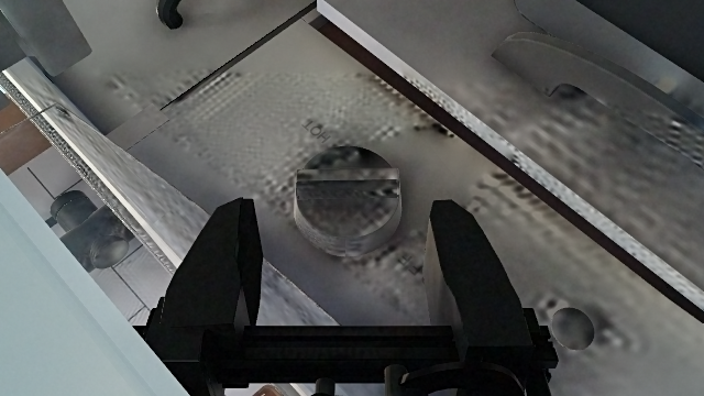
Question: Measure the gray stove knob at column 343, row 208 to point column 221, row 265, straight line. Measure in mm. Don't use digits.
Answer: sixty-nine millimetres

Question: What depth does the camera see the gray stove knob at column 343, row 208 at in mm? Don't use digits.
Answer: one hundred eighty-eight millimetres

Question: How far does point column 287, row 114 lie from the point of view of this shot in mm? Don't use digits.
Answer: two hundred twenty-four millimetres

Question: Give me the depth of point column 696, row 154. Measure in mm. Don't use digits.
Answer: one hundred eighty-four millimetres

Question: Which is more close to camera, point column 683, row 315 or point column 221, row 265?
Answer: point column 221, row 265

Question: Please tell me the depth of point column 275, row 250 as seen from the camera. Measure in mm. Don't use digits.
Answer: one hundred ninety-five millimetres

